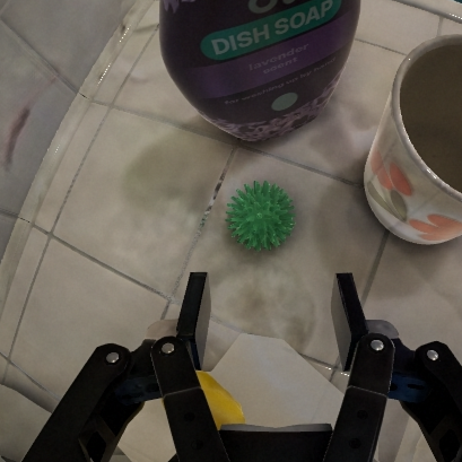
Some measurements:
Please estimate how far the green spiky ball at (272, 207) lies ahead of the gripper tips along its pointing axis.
5.1 cm
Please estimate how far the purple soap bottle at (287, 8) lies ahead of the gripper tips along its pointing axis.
3.3 cm
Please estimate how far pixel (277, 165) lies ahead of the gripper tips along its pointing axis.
10.0 cm
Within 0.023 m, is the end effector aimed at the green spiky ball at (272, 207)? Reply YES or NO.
YES
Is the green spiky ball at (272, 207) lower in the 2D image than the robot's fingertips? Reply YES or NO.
NO
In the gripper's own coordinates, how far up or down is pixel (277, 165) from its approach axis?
up 1.4 cm
